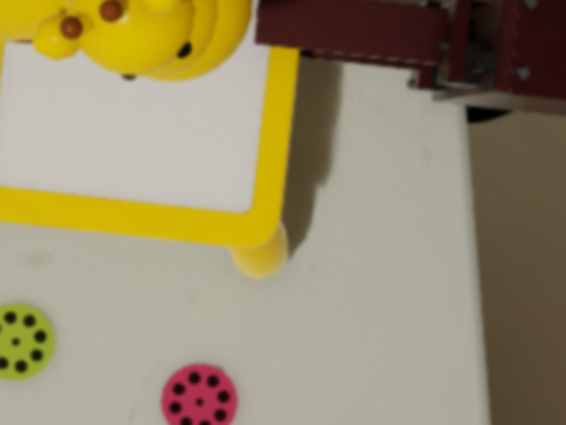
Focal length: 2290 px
Prompt: what depth is pixel (166, 409) at
(Unit: inches)
Response: 40.1 in

Prompt: what depth is the pink slide disc at pixel (196, 395) at
(Unit: inches)
Response: 40.2 in

Prompt: what depth is the green slide disc at pixel (11, 353) at
(Unit: inches)
Response: 39.8 in

Prompt: what depth is pixel (127, 115) at
(Unit: inches)
Response: 36.6 in

Prompt: what depth is pixel (226, 395) at
(Unit: inches)
Response: 40.2 in

Prompt: what depth is pixel (47, 325) at
(Unit: inches)
Response: 39.8 in

Prompt: i need the depth for pixel (339, 51)
(Unit: inches)
Response: 35.6 in

Prompt: I want to know how far pixel (33, 1) is from the camera. (Unit: inches)
Response: 30.7 in

